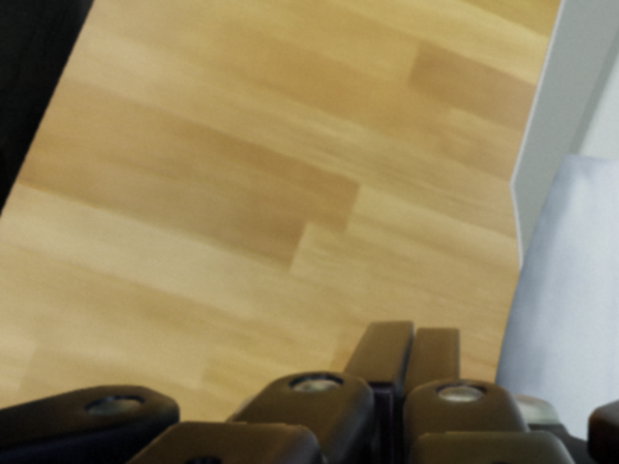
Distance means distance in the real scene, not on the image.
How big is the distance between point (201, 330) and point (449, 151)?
14.9cm

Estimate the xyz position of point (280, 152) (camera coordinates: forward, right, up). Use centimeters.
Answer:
(40.3, -1.3, 4.0)

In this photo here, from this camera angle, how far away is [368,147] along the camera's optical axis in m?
0.404

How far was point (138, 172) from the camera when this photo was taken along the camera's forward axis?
402 millimetres

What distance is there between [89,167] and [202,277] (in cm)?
7.4

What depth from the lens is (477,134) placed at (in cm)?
40.5

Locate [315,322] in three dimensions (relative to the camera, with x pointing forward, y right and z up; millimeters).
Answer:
(403, 5, -44)

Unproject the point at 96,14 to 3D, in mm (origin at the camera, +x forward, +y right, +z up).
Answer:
(402, -99, 105)

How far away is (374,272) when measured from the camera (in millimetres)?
404

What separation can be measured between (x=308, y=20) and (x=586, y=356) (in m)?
0.318

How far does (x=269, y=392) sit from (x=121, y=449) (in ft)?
0.048

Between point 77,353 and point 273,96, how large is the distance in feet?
0.492

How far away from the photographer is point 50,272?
402 millimetres

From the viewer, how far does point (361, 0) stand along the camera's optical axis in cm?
40.4

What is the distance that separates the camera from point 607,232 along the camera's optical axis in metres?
0.114

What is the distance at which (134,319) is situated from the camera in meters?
0.402

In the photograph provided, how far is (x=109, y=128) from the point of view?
0.402 m
